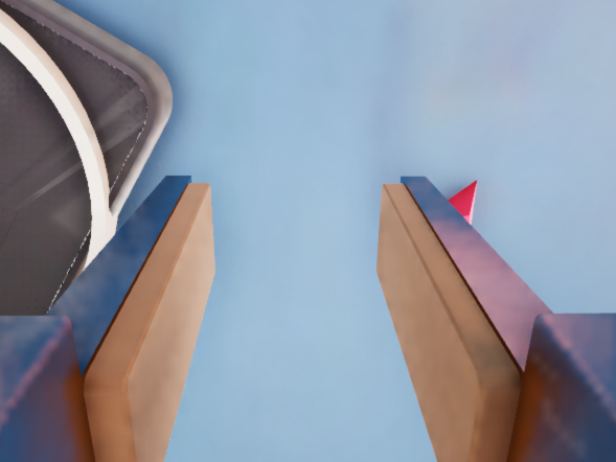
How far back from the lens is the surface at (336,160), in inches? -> 4.8 inches
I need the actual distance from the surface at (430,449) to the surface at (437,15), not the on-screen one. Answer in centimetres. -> 11.6 centimetres
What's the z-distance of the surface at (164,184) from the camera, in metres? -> 0.078 metres
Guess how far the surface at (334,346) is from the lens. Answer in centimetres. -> 14.2 centimetres
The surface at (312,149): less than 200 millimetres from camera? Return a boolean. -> True
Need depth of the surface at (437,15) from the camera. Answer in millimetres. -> 110 millimetres
